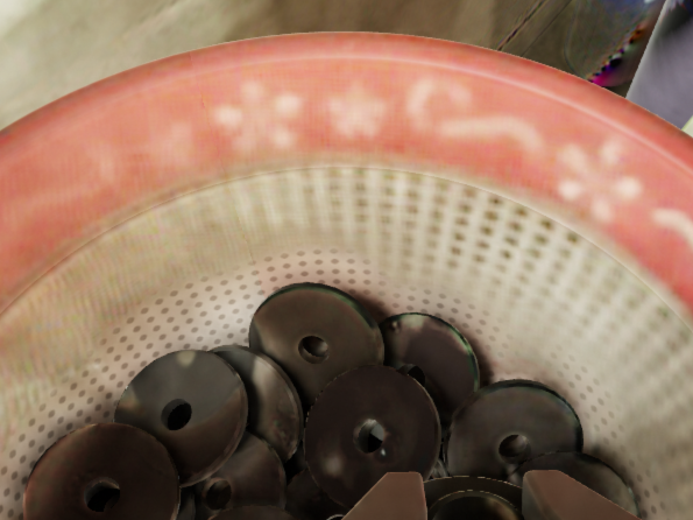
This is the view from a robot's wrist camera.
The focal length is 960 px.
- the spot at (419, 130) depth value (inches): 7
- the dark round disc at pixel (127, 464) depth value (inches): 8
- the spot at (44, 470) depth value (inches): 8
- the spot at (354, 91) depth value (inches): 7
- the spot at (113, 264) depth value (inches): 7
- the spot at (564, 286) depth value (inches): 7
